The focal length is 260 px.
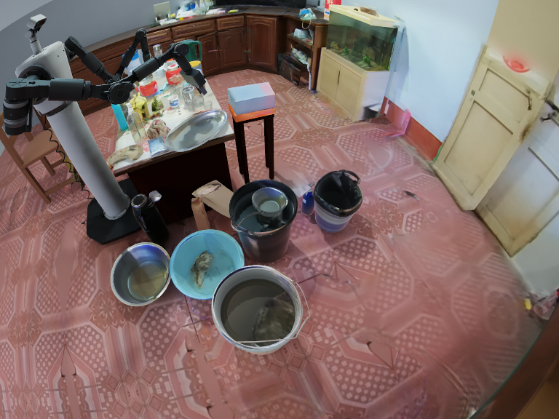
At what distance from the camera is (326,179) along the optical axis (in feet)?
4.632

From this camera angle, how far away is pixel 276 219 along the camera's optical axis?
121.1 centimetres

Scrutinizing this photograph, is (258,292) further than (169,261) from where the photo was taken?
No

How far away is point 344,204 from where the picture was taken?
1.493 meters

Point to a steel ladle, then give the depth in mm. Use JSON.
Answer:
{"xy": [273, 206], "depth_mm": 1256}

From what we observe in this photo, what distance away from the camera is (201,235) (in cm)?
131.0

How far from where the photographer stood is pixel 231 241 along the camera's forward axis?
128.6 centimetres

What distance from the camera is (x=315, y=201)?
133.1 cm

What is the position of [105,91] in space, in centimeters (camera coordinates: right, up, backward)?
(-61.6, 41.8, -71.8)

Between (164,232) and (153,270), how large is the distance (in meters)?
0.221

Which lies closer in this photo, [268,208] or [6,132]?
[6,132]

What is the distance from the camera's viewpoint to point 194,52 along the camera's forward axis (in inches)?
64.87

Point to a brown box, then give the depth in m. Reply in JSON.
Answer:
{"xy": [204, 222], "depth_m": 1.389}

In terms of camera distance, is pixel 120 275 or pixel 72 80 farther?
pixel 120 275

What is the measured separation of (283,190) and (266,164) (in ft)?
1.858

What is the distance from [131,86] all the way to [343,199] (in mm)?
1215

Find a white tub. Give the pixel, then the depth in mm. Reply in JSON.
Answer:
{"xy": [253, 322], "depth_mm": 919}

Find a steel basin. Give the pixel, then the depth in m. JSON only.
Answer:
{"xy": [138, 288], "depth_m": 1.220}

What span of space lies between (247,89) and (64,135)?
0.978 meters

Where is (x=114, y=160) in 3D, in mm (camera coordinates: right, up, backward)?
(-765, 228, -1037)

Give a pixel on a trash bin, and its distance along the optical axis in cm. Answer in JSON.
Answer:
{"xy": [332, 207], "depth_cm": 126.1}

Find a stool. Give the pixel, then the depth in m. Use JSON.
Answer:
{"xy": [269, 141], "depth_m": 1.472}

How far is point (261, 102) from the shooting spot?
1237 mm
